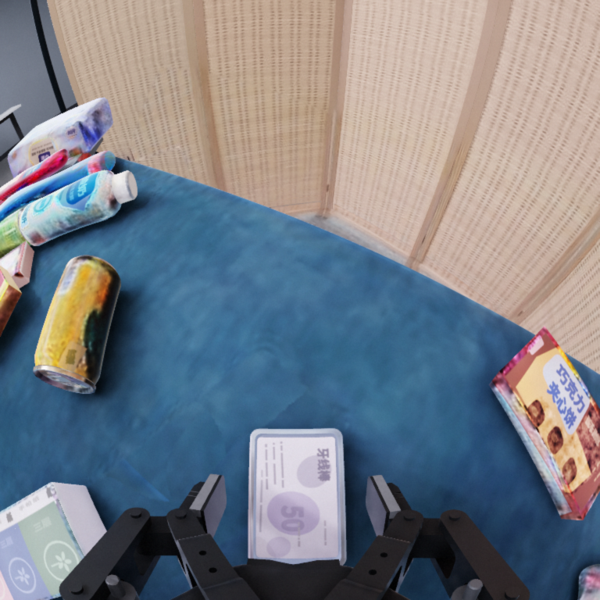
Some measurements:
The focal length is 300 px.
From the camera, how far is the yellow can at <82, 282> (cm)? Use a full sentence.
From the viewpoint of this photo, the yellow can at <82, 282> is 19.6 centimeters away.
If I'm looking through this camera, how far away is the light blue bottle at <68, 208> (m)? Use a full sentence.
Looking through the camera, the light blue bottle at <68, 208> is about 0.274 meters away.
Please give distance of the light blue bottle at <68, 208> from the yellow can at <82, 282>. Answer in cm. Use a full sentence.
Going straight from the light blue bottle at <68, 208> to the yellow can at <82, 282> covers 16.5 centimeters.
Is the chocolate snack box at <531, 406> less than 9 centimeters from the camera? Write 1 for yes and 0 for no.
0
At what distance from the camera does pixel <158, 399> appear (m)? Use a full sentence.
Pixel <158, 399> is at a depth of 0.202 meters.
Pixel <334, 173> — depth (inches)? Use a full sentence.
The z-distance from the camera to pixel <334, 173> is 49.3 inches.
